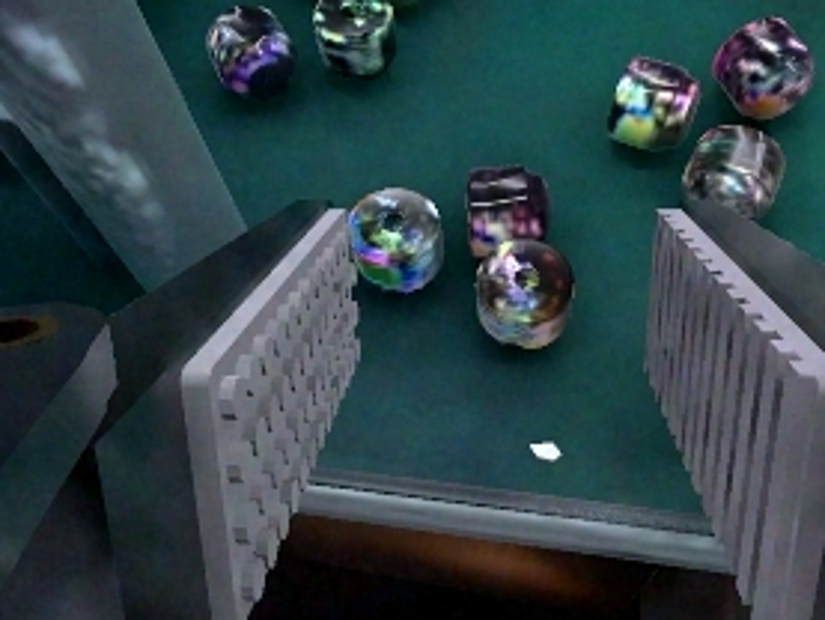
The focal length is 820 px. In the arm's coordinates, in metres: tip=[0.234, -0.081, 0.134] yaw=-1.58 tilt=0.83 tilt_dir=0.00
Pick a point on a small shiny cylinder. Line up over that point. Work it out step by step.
Small shiny cylinder: pixel (534, 290)
Going straight down, the gripper lands at: (502, 445)
Gap right in the image: about 0.006 m
Gap up in the image: about 0.025 m
Image right, in the arm's axes = (cos(yaw), sin(yaw)) = (cos(-1.58), sin(-1.58)) = (-0.009, -1.000)
Image up, in the arm's axes = (-sin(yaw), cos(yaw)) = (1.000, -0.009)
Move = gap right * image right + gap up * image up = 0.006 * (-0.009, -1.000) + 0.025 * (1.000, -0.009) = (0.025, -0.006) m
Target = tip + move = (0.234, -0.081) + (0.025, -0.006) = (0.259, -0.087) m
Distance to move = sqrt(0.025^2 + (-0.006)^2) = 0.026 m
Lined up already (within 0.02 m)? 0.026 >= 0.02, so no
